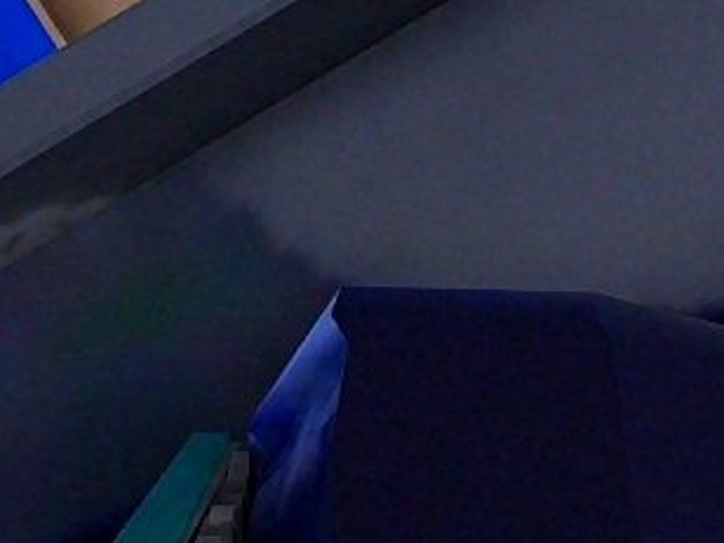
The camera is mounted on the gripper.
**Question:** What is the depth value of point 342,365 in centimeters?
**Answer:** 11.0 centimetres

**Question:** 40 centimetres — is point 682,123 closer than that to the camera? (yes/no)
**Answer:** yes

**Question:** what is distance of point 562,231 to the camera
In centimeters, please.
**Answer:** 22.6 centimetres

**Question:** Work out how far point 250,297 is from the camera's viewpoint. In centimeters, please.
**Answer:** 23.7 centimetres

